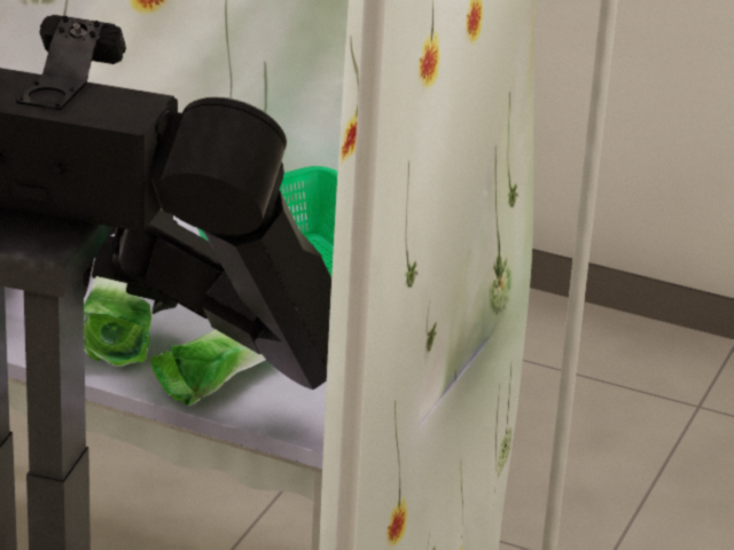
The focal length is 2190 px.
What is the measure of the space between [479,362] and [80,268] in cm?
87.2

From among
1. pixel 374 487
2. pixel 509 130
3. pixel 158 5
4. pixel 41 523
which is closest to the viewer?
pixel 41 523

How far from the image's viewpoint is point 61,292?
232.0cm

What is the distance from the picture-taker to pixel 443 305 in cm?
286.4

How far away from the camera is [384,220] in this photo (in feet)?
8.439

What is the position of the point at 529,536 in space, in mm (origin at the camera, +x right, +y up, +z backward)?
(289, -467, -3894)

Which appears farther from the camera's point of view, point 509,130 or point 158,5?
point 158,5

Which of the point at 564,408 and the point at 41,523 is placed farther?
the point at 564,408

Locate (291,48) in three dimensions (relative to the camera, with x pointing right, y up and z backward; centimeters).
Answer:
(-11.0, 33.3, -321.2)

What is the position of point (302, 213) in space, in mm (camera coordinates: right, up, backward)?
(-99, 94, -3341)

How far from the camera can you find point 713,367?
443.4 centimetres

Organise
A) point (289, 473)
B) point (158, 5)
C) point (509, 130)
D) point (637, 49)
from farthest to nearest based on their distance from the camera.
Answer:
point (637, 49)
point (289, 473)
point (158, 5)
point (509, 130)

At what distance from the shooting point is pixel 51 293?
2325 mm

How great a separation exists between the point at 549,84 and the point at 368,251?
215.6 cm

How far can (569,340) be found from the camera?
3339mm

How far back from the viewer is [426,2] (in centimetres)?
252.3

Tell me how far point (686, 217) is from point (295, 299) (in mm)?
2075

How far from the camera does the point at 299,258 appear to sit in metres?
2.503

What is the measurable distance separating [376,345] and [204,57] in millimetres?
807

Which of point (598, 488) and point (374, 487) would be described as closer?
point (374, 487)

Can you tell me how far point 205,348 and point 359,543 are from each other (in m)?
0.321

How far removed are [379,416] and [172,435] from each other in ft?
3.380

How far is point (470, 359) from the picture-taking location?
9.963ft
